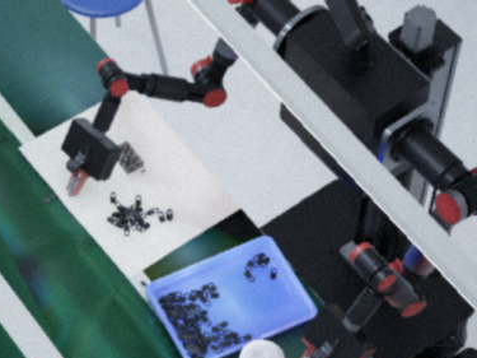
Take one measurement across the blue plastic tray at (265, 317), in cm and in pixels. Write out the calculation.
Actual size ≈ 33.2 cm
Edges: (166, 328), (293, 273)
Size in the image = sqrt((293 - 166)^2 + (328 - 273)^2) = 138 px
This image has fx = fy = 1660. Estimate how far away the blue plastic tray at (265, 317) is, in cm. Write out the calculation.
Depth = focal length * actual size / size in the image = 1660 * 33.2 / 138 = 399.4 cm
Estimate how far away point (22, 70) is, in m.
4.32
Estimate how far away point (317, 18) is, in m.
3.67
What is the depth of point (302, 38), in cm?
364.0
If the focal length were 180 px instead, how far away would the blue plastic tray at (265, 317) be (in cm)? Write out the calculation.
Depth = focal length * actual size / size in the image = 180 * 33.2 / 138 = 43.3 cm
